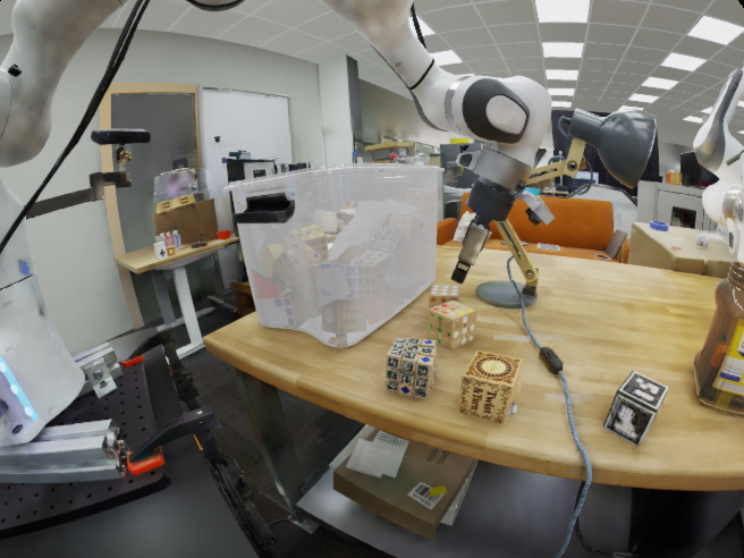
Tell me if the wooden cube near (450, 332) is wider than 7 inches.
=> No
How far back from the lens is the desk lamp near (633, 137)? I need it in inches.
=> Approximately 14.2 inches.
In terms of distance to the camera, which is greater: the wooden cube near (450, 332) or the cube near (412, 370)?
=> My answer is the wooden cube.
